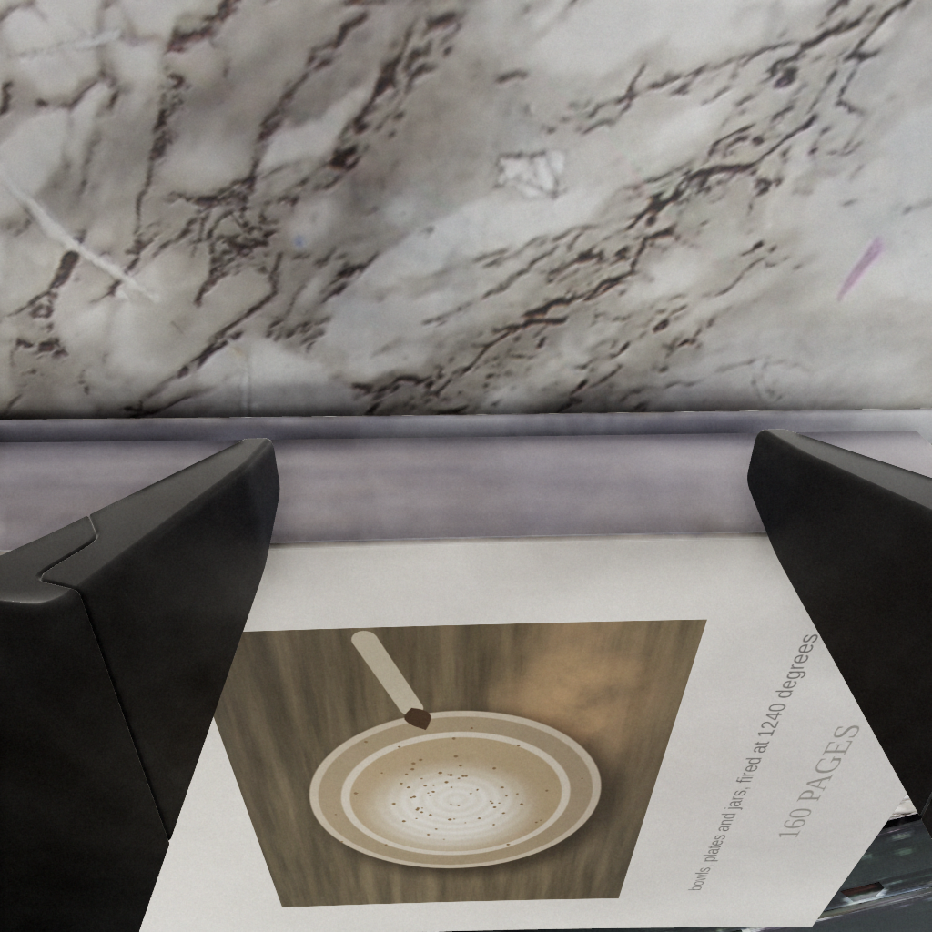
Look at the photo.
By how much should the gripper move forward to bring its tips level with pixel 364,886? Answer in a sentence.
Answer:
In the gripper's forward direction, the gap from the tips to pixel 364,886 measures 5 millimeters.
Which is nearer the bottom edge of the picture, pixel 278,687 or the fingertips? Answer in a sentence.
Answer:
Pixel 278,687 is nearer the bottom of the picture than the fingertips.
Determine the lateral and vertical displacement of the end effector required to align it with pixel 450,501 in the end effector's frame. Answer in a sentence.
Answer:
In the plane at right angles to the fingers, the tool must move to align with pixel 450,501 by 11 millimeters left and 12 millimeters down.
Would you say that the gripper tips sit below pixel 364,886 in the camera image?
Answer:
No.
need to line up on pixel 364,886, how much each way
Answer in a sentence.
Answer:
The planar move that aligns the end effector with pixel 364,886 is 36 millimeters left and 132 millimeters down.
